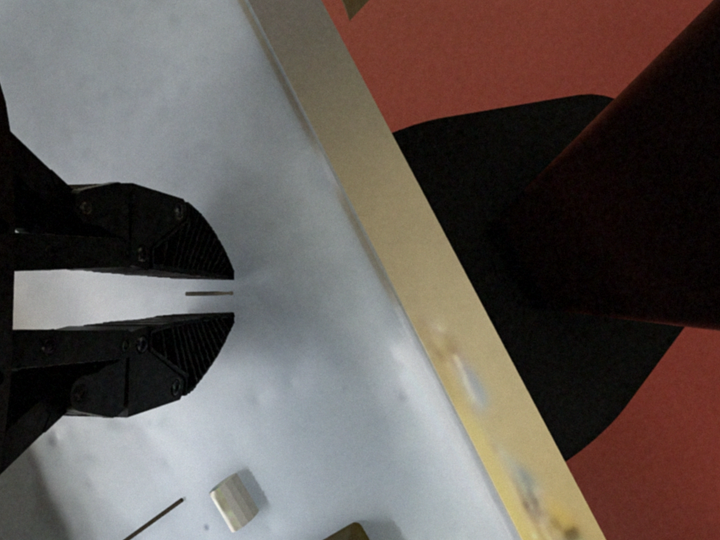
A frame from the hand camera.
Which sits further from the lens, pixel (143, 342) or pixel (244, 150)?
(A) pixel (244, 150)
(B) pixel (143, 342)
(A) pixel (244, 150)
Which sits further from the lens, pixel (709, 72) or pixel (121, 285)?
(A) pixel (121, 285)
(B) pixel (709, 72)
(A) pixel (121, 285)
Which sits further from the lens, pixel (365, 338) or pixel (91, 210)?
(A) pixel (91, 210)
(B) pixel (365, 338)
(B) pixel (365, 338)
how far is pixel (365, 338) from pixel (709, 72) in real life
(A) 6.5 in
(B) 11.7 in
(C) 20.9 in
(A) 6.5 in
